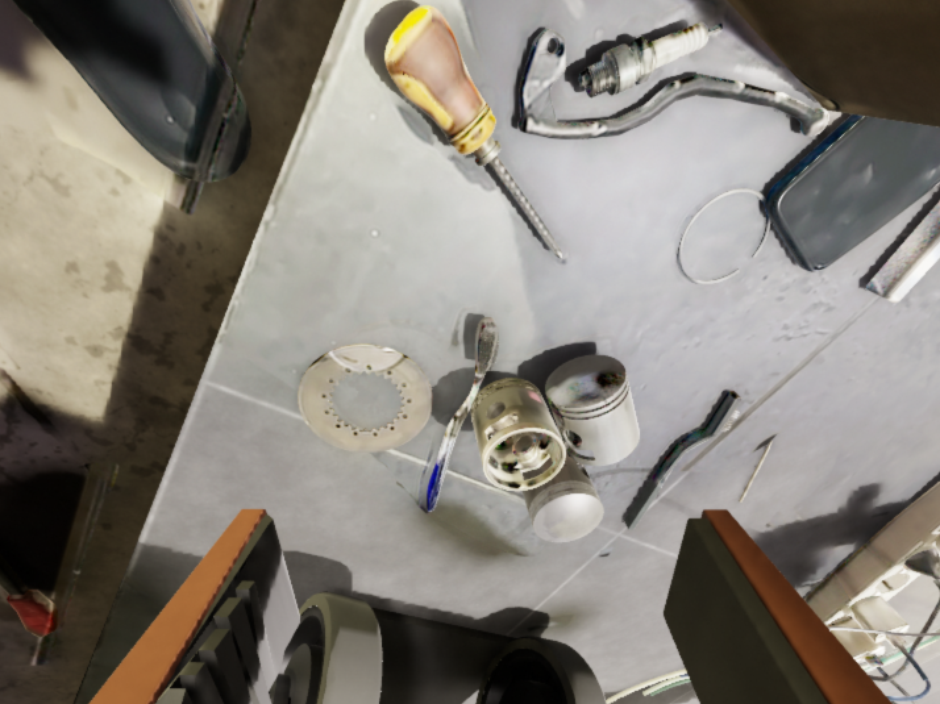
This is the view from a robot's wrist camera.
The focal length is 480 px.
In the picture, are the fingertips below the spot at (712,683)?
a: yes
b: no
b
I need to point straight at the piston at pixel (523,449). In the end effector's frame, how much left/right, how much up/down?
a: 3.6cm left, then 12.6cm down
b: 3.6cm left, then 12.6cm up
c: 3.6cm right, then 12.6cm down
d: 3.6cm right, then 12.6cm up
c
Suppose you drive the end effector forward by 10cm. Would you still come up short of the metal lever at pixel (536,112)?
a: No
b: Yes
b
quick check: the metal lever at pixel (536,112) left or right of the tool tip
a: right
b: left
a
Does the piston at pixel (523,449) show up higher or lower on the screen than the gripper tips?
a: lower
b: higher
b
